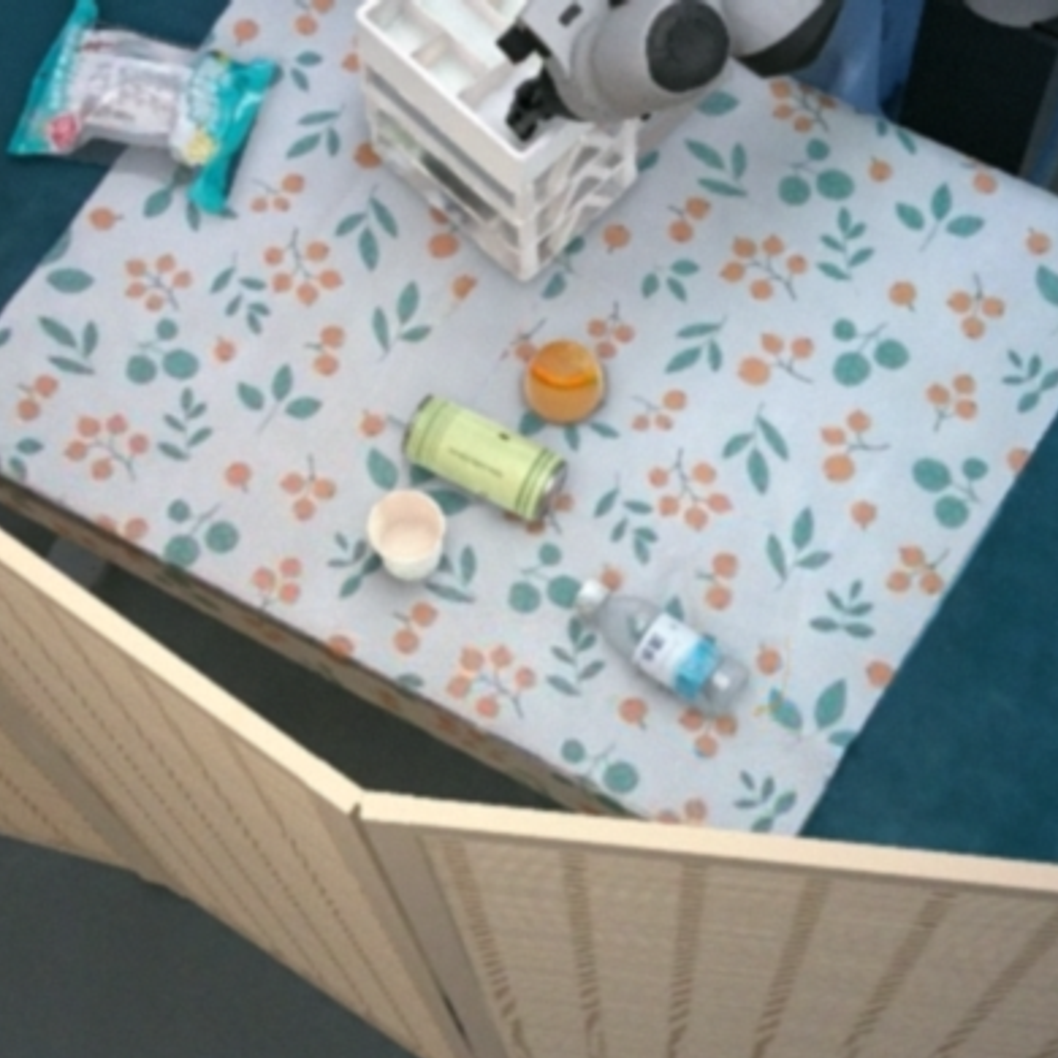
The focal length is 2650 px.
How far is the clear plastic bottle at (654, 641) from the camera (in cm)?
240.9
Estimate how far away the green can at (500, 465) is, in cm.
246.0
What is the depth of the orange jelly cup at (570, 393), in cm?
258.8
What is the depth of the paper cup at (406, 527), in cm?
246.9
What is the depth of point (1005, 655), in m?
2.38
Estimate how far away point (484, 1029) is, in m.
2.21
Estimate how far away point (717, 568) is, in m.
2.43
